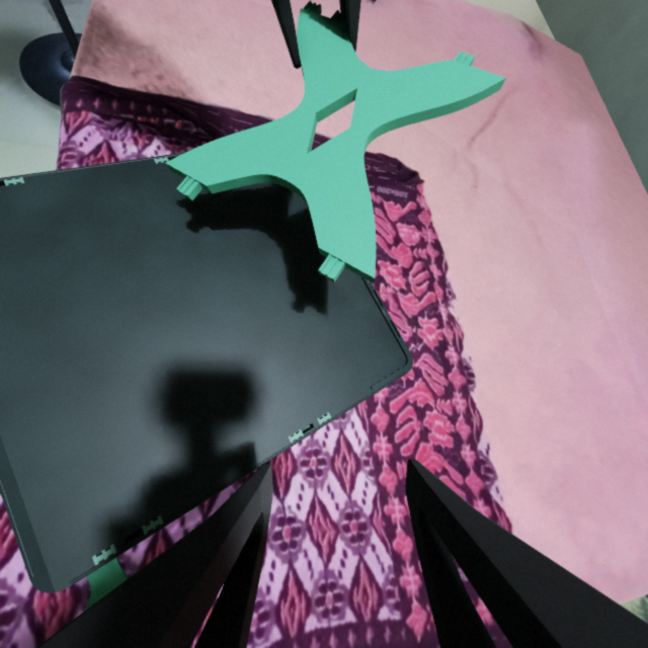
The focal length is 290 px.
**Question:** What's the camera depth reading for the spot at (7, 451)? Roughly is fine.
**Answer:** 5 in

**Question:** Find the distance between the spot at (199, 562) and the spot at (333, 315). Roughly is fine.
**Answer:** 6 in

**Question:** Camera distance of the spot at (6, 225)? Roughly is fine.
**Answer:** 6 in

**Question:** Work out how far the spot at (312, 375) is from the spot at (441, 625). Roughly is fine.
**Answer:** 5 in

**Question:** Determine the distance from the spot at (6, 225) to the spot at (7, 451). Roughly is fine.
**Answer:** 5 in

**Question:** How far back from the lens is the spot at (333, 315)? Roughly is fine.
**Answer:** 8 in

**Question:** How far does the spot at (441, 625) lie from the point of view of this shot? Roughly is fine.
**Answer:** 3 in

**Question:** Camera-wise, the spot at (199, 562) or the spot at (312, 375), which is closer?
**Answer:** the spot at (199, 562)

